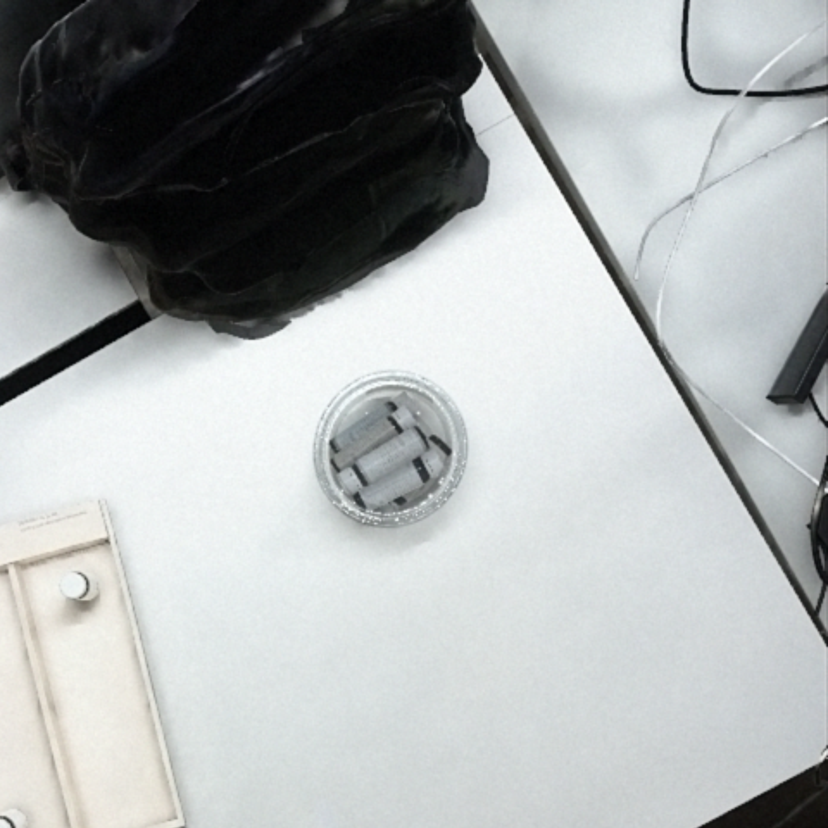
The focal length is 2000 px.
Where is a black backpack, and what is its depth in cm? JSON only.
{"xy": [278, 218], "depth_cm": 158.3}
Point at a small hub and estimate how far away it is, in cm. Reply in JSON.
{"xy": [808, 349], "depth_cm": 162.7}
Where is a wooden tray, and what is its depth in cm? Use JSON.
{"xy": [49, 713], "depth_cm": 169.6}
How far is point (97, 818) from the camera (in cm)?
171.0
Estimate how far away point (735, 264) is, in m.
1.67
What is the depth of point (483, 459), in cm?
168.9
